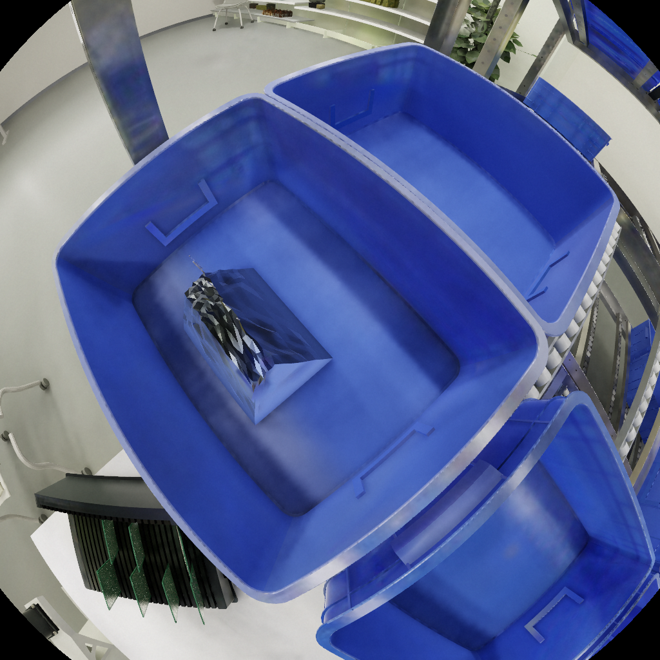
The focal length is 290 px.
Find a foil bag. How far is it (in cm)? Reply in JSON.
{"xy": [261, 344], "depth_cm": 25.8}
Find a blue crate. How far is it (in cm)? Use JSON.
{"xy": [301, 526], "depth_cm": 27.4}
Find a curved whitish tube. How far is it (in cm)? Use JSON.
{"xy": [37, 465], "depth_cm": 56.7}
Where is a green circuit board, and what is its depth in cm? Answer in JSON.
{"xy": [110, 571], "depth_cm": 21.5}
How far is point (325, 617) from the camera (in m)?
0.163
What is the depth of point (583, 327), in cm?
91.8
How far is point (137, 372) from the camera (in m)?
0.269
